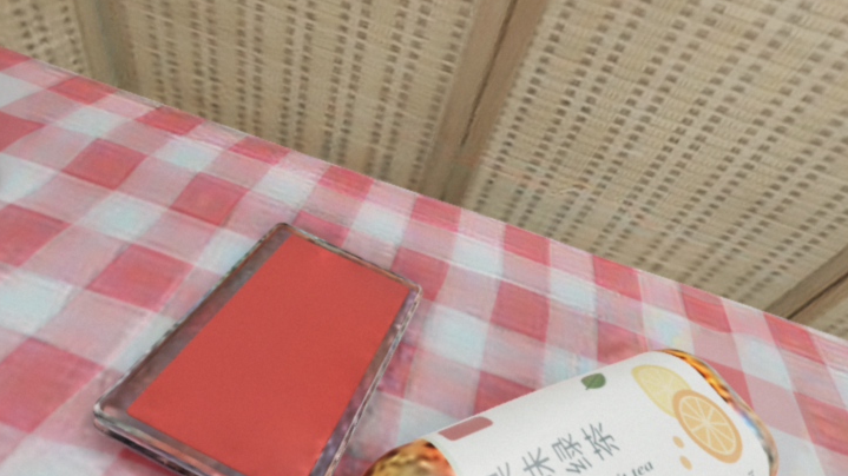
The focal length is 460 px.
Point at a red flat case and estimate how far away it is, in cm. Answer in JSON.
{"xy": [251, 346], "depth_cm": 18.7}
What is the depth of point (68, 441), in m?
0.162
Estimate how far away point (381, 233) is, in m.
0.273
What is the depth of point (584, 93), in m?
0.491
